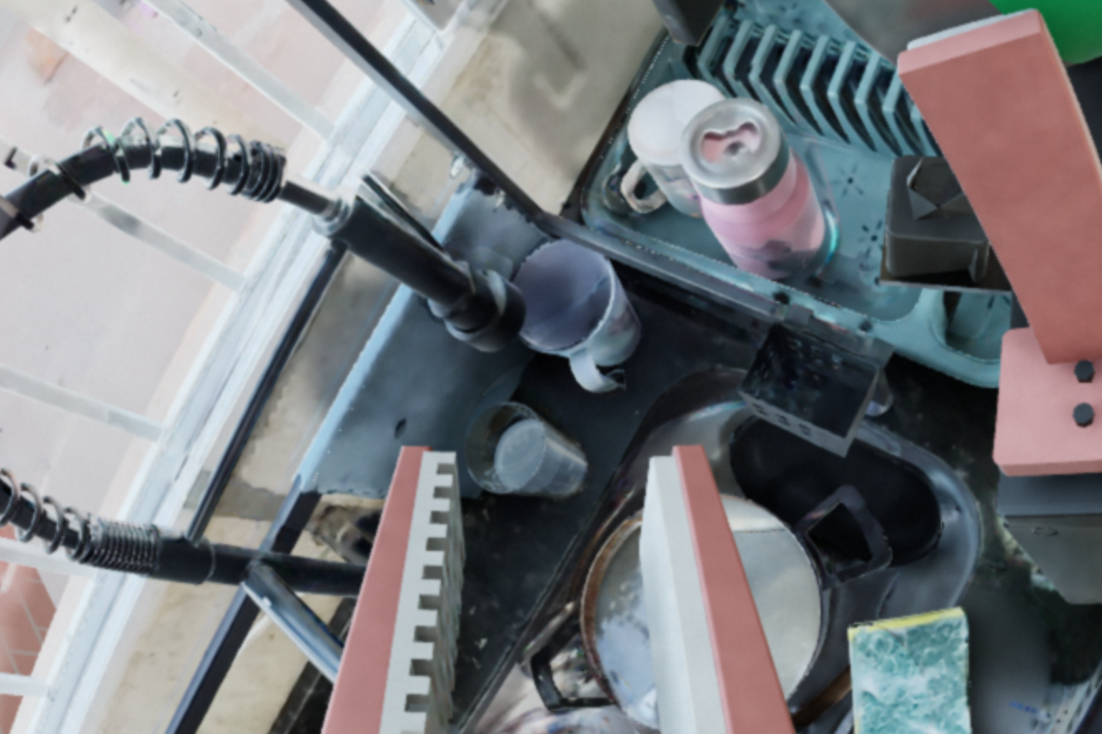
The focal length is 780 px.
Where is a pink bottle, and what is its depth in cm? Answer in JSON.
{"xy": [723, 165], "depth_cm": 49.8}
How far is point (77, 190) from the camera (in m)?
0.26
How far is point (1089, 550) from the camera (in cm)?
12.4
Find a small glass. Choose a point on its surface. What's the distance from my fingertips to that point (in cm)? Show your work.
Where the fingertips would meet: at (552, 504), depth ≈ 9.9 cm
Small glass: at (556, 465), depth ≈ 55.7 cm
Forward = object depth − fingertip depth = 55.7 − 9.9 = 45.8 cm
Right of the fingertips ≈ 1.2 cm
Down from the fingertips ≈ 11.0 cm
Total distance = √(forward² + right² + down²) = √(45.8² + 1.2² + 11.0²) = 47.1 cm
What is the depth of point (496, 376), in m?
0.63
